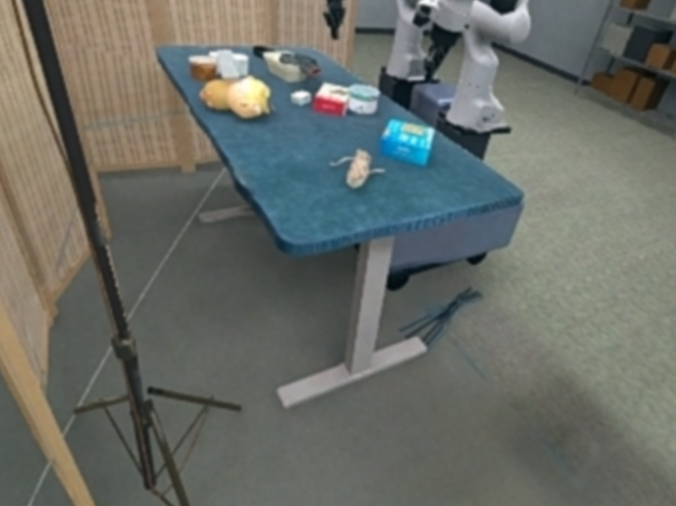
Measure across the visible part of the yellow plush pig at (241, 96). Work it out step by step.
True size ≈ 20.8 cm
Endpoints: (199, 96), (268, 96)
Size in the image = 268 − 199 = 69 px
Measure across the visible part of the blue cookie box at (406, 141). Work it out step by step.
True size ≈ 13.7 cm
Endpoints: (383, 136), (430, 147)
Size in the image = √((430 − 383)² + (147 − 136)²) = 48 px
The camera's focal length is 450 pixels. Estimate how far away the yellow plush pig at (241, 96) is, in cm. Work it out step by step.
Distance from the camera = focal length × true size ÷ size in the image = 450 × 20.8 ÷ 69 = 135.7 cm
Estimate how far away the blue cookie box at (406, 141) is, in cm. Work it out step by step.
Distance from the camera = focal length × true size ÷ size in the image = 450 × 13.7 ÷ 48 = 128.4 cm
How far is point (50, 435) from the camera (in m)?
0.630
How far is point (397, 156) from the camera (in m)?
1.286
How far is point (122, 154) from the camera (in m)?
2.271
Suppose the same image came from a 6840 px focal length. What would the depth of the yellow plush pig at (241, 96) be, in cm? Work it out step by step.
Distance from the camera = focal length × true size ÷ size in the image = 6840 × 20.8 ÷ 69 = 2061.9 cm
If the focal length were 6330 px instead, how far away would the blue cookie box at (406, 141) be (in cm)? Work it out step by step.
Distance from the camera = focal length × true size ÷ size in the image = 6330 × 13.7 ÷ 48 = 1806.7 cm
